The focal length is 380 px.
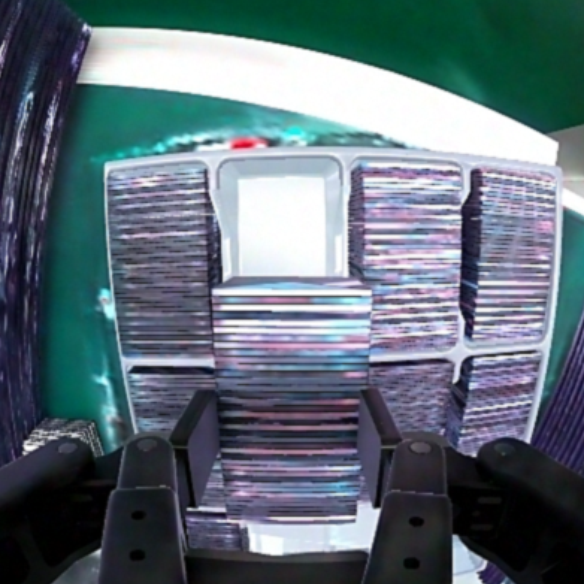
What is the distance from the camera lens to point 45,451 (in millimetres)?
68

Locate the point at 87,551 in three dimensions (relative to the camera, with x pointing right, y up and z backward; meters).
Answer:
(-0.049, -0.061, -0.066)

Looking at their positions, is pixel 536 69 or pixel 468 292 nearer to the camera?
pixel 468 292

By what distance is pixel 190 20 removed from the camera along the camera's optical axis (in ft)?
0.675

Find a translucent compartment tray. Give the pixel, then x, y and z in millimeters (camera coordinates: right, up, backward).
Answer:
[296, 236], at (2, 31, -213)

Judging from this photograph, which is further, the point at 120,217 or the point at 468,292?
the point at 468,292

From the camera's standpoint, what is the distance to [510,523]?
7.1 centimetres

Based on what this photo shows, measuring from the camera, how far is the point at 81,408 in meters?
0.235

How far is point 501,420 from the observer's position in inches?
7.52

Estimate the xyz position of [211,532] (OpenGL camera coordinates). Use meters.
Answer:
(-0.051, -0.149, -0.201)

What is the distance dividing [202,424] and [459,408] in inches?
6.13

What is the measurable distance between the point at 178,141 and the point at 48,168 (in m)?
0.086

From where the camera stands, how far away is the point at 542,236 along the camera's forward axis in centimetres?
17.0

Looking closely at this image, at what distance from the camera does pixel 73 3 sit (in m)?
0.198

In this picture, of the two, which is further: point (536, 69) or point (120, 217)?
point (536, 69)

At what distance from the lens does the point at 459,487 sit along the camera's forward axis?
0.223 feet

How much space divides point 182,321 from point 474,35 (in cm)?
27.0

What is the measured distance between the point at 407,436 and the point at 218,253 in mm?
143
